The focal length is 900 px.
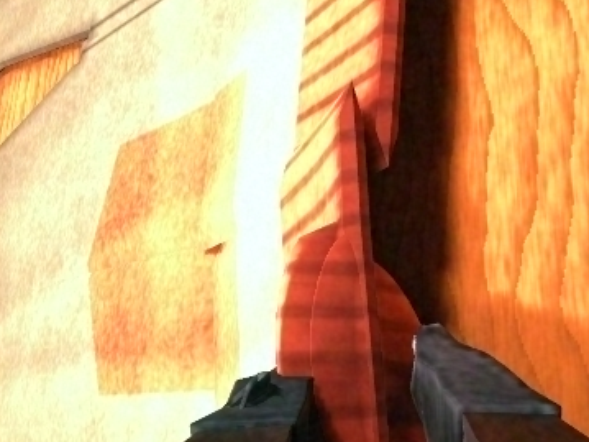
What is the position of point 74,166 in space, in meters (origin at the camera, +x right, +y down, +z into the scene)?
(-0.068, -0.017, 0.283)

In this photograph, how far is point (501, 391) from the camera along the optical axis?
112 mm

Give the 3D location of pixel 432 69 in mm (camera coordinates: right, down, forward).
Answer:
(26, -29, 172)

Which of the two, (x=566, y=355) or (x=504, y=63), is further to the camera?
(x=504, y=63)

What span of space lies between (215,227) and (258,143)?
0.085ft

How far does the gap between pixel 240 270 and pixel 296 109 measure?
3.7 cm

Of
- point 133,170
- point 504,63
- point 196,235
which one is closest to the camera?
point 504,63

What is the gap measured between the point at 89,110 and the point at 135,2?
0.120 feet

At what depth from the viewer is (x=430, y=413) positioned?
0.412 feet

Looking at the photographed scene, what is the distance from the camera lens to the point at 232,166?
202mm

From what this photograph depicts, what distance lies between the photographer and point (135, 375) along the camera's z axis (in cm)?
22.9

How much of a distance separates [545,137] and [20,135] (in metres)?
0.226

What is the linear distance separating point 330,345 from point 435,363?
15mm

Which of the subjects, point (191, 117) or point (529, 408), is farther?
point (191, 117)

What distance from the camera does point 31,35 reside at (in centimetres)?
33.5

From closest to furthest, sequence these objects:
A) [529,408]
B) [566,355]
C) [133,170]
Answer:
1. [529,408]
2. [566,355]
3. [133,170]

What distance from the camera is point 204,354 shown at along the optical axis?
0.208m

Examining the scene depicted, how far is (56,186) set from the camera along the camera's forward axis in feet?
0.954

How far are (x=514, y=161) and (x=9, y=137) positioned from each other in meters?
0.232

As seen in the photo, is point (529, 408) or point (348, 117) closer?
point (529, 408)

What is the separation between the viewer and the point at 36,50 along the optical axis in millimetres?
329

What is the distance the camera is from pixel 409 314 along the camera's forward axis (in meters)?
0.144

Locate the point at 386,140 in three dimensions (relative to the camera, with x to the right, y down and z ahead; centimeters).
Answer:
(1.5, -1.3, 14.4)
